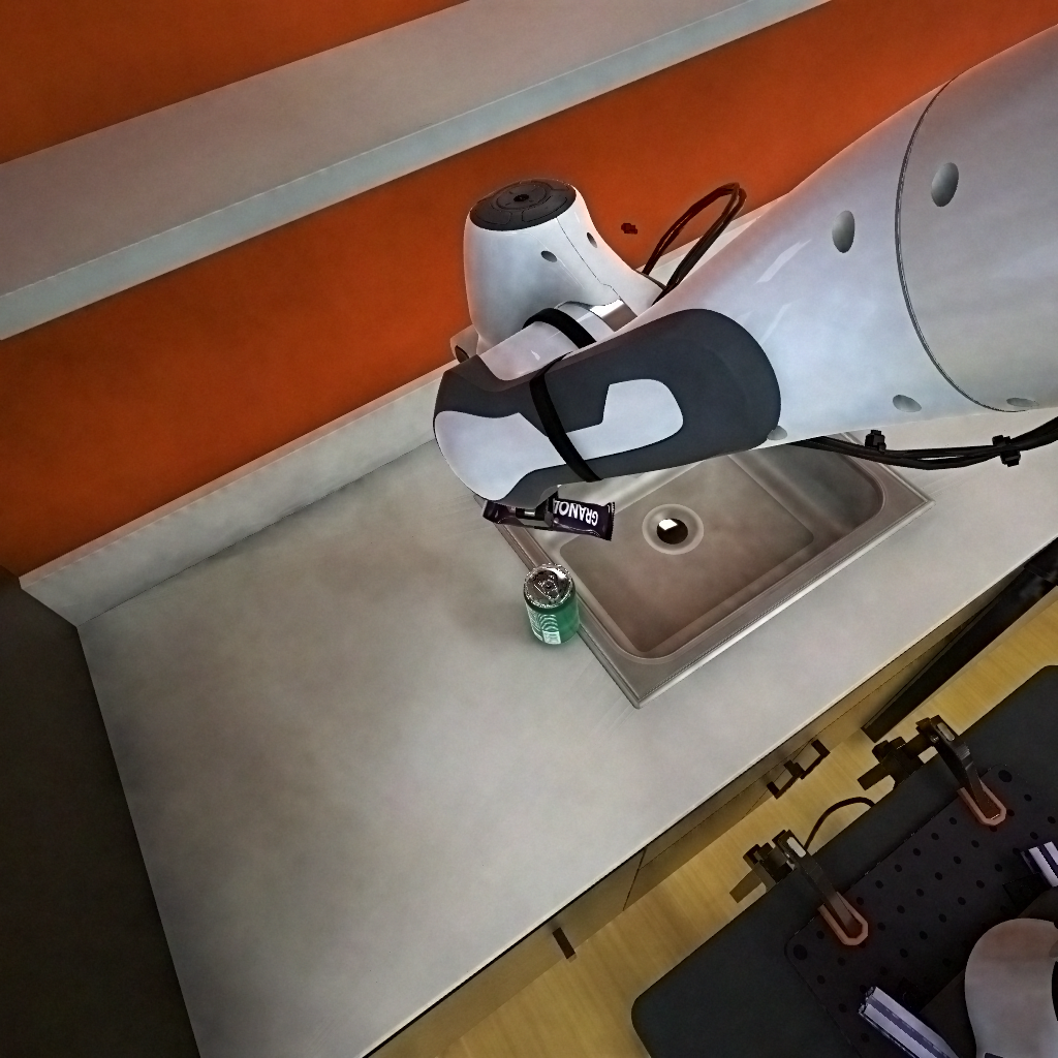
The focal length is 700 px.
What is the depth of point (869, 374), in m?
0.238
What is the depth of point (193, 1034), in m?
0.646
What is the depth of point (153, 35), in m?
0.546
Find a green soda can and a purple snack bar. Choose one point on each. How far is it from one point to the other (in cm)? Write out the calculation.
Green soda can: at (547, 583), depth ≈ 76.0 cm
Purple snack bar: at (599, 520), depth ≈ 72.2 cm
Difference across the image ≈ 8.6 cm
Depth difference = 76.0 − 72.2 = 3.8 cm
Distance = √(difference across the image² + depth difference²) = √(8.6² + 3.8²) = 9.4 cm
